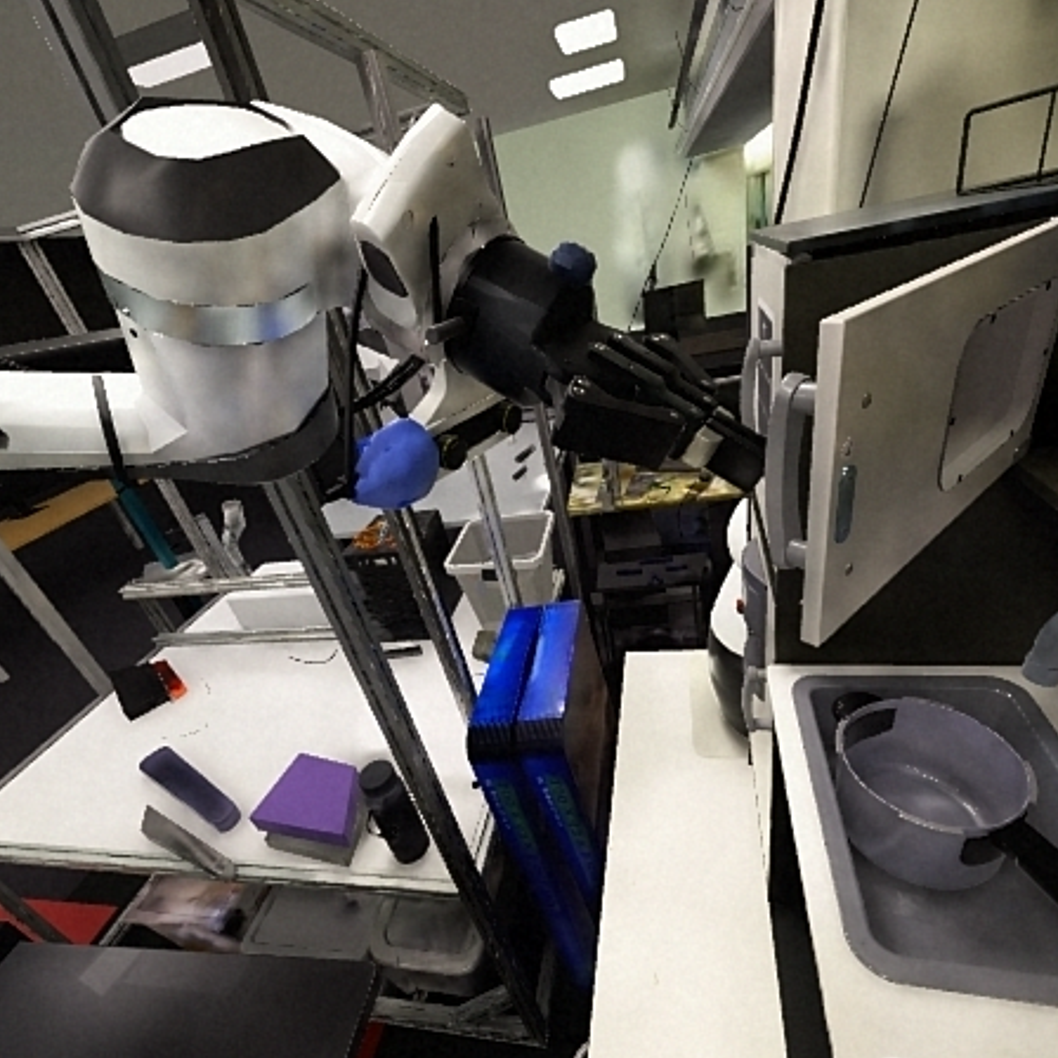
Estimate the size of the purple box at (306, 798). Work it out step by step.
Real size ≈ 19.5 cm
Edge pixels: (298, 838), (315, 755)
Size in pixels = √((315 - 298)² + (838 - 755)²) = 85 px
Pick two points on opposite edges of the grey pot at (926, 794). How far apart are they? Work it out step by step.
Real size ≈ 11.1 cm
Edge pixels: (965, 887), (1009, 744)
Size in pixels = √((1009 - 965)² + (887 - 744)²) = 150 px
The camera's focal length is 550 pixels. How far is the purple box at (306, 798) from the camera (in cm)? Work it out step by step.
Depth = focal length × real size / size in pixels = 550 × 19.5 / 85 = 126.2 cm
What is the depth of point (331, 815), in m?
1.196
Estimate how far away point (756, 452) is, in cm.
26.5
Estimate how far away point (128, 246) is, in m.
0.224
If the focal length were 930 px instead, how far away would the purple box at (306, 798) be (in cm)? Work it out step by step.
Depth = focal length × real size / size in pixels = 930 × 19.5 / 85 = 213.4 cm
